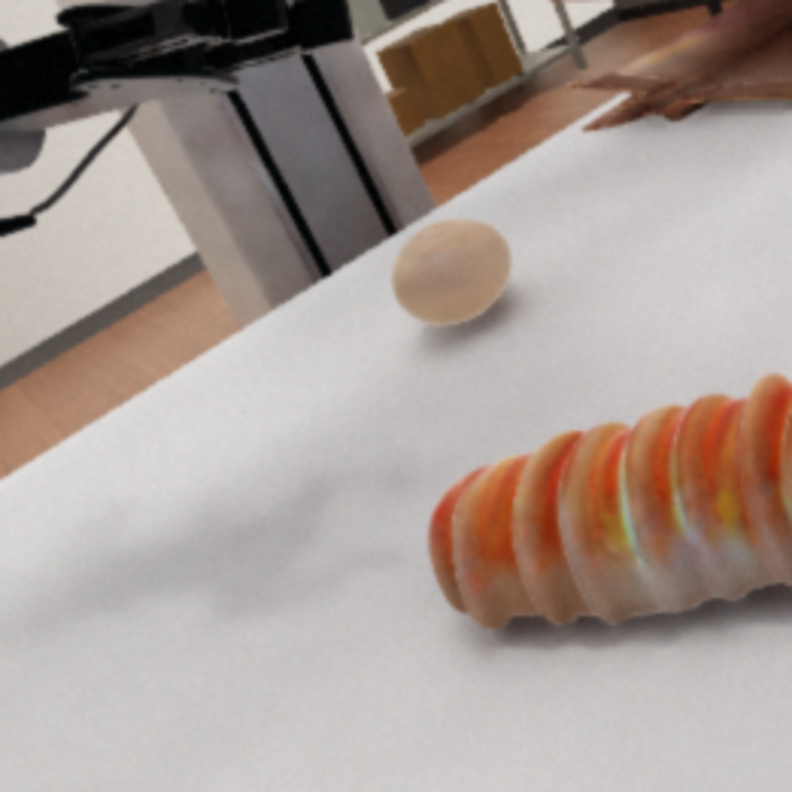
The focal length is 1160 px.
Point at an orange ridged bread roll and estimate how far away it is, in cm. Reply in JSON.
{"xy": [751, 502], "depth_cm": 30.0}
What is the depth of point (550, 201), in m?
0.728
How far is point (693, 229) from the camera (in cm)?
58.0
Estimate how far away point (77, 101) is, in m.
0.430
